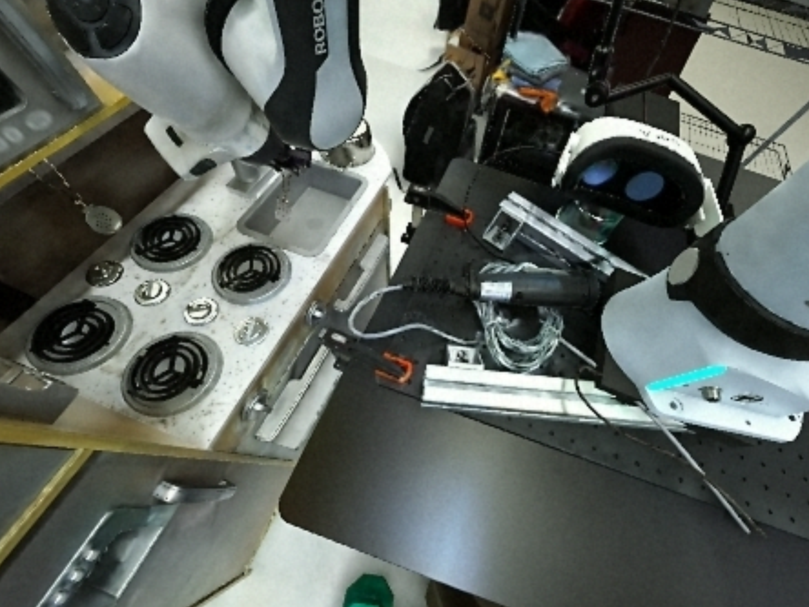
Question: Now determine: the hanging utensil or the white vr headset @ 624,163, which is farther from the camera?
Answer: the hanging utensil

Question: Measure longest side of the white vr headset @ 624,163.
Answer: 8.1 inches

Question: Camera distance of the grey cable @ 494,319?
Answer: 15.5 inches

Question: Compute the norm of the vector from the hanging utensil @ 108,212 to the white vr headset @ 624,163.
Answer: 31.9 inches

